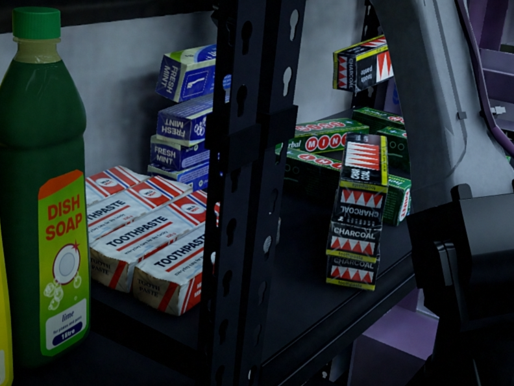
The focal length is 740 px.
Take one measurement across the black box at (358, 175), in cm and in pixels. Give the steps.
True size ≈ 4.6 cm
Edge pixels: (340, 173), (388, 180)
Size in the image = √((388 - 340)² + (180 - 173)²) = 49 px
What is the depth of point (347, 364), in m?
1.829
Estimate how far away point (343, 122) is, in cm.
117.3
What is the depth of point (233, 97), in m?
0.441
